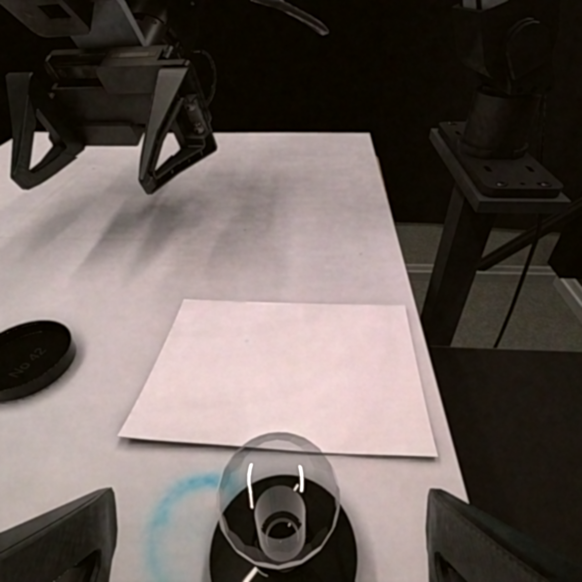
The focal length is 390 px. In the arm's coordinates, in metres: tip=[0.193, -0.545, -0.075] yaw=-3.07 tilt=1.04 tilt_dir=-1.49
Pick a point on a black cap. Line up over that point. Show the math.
Black cap: pixel (27, 367)
Where the gripper would land: (270, 537)
Gap right in the image ~ -0.146 m
Gap up in the image ~ 0.109 m
Image right, in the arm's axes = (cos(yaw), sin(yaw)) = (cos(-3.07), sin(-3.07)) = (-0.997, -0.072)
Image up, in the arm's axes = (-sin(yaw), cos(yaw)) = (0.072, -0.997)
Move = gap right * image right + gap up * image up = -0.146 * (-0.997, -0.072) + 0.109 * (0.072, -0.997) = (0.153, -0.098) m
Goal = tip + move = (0.193, -0.545) + (0.153, -0.098) = (0.346, -0.643) m
Length of the move = sqrt(0.153**2 + (-0.098)**2) = 0.182 m
Lined up before the move (within 0.02 m)? 0.182 >= 0.02, so no
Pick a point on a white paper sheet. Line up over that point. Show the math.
White paper sheet: pixel (257, 380)
Where the gripper would land: (270, 537)
Gap right in the image ~ -0.014 m
Gap up in the image ~ 0.097 m
Image right, in the arm's axes = (cos(yaw), sin(yaw)) = (cos(-3.07), sin(-3.07)) = (-0.997, -0.072)
Image up, in the arm's axes = (-sin(yaw), cos(yaw)) = (0.072, -0.997)
Move = gap right * image right + gap up * image up = -0.014 * (-0.997, -0.072) + 0.097 * (0.072, -0.997) = (0.021, -0.096) m
Goal = tip + move = (0.193, -0.545) + (0.021, -0.096) = (0.214, -0.641) m
Length of the move = sqrt(0.021**2 + (-0.096)**2) = 0.098 m
Lined up before the move (within 0.02 m)? 0.098 >= 0.02, so no
